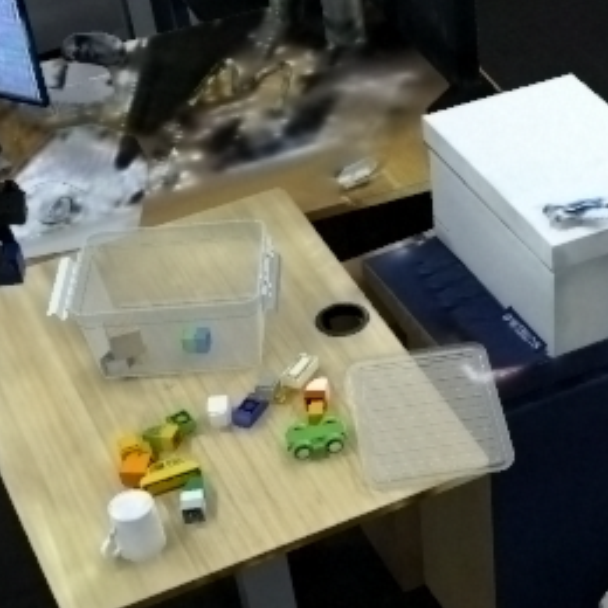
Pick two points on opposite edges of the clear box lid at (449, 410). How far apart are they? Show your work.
Actual size ≈ 23.6 cm
Endpoints: (355, 425), (500, 403)
Apparent size = sqrt((500 - 355)^2 + (425 - 403)^2) = 147 px
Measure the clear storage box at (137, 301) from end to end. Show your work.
Actual size ≈ 37.6 cm
Endpoints: (49, 308), (280, 290)
Apparent size = sqrt((280 - 49)^2 + (308 - 290)^2) = 232 px
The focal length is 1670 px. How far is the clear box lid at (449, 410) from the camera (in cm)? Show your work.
Depth = focal length * actual size / apparent size = 1670 * 23.6 / 147 = 268.1 cm
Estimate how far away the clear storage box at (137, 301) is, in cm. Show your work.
Depth = focal length * actual size / apparent size = 1670 * 37.6 / 232 = 270.7 cm
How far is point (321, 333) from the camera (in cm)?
287.9
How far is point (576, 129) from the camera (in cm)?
307.2
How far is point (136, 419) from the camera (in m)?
2.73
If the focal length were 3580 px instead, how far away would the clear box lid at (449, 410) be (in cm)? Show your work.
Depth = focal length * actual size / apparent size = 3580 * 23.6 / 147 = 574.7 cm
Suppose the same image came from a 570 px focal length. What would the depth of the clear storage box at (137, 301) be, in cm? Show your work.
Depth = focal length * actual size / apparent size = 570 * 37.6 / 232 = 92.4 cm
